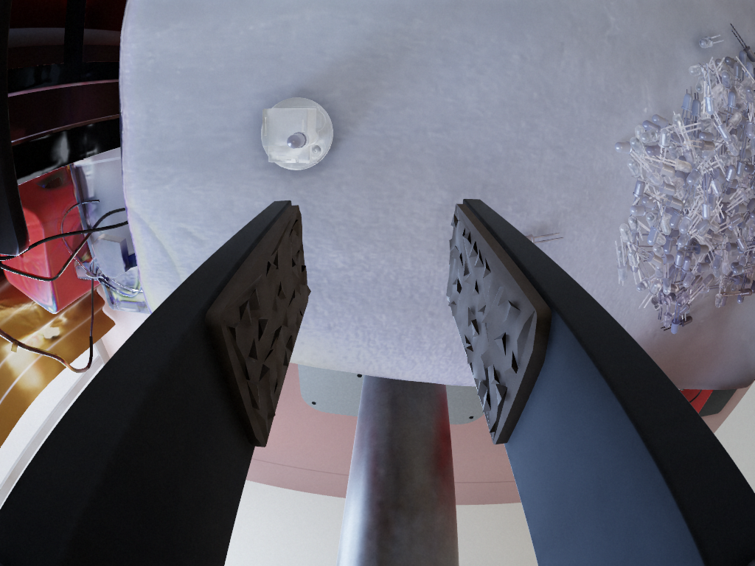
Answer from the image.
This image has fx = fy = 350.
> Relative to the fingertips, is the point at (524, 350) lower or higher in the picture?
lower
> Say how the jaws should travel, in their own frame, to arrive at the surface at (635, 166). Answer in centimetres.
right by 11.5 cm, up by 2.2 cm, forward by 5.4 cm
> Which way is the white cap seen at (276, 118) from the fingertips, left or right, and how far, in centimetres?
left by 3.5 cm
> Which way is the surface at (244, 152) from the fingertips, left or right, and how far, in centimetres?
left by 5.6 cm
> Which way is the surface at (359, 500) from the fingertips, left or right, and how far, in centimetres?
left by 2.2 cm
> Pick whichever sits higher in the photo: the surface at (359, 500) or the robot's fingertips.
the robot's fingertips
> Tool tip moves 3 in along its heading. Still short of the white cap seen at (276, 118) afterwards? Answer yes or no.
no
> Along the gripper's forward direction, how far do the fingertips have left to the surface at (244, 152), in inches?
~2.7 in
